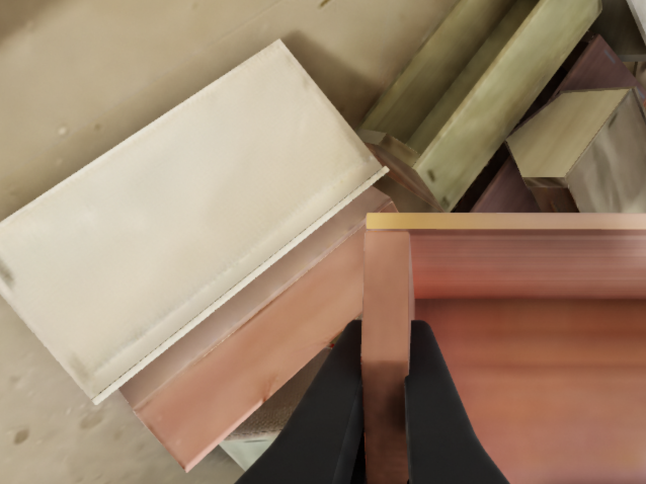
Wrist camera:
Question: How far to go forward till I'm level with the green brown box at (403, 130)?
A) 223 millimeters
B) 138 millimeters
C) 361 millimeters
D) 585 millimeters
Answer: A

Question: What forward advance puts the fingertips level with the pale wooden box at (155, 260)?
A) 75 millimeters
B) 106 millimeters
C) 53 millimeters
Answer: B

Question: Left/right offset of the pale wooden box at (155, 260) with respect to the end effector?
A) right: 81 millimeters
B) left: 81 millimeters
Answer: B

